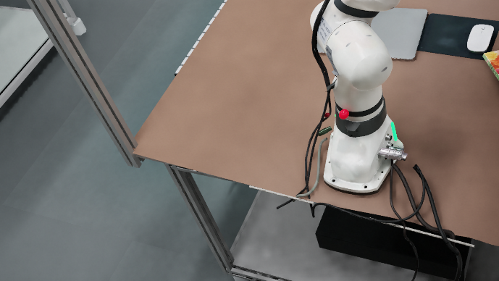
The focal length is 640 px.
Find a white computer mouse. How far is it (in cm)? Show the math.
Pixel: (478, 34)
Endpoints: (469, 35), (490, 41)
Apparent span = sqrt((490 - 469)^2 + (41 - 35)^2) = 22 px
True span: about 6.1 cm
Distance from the camera = focal length * true span / apparent span = 640 * 6.1 / 22 = 177.5 cm
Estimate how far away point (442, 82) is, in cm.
170.4
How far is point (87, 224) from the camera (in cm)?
261.3
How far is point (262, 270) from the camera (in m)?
2.157
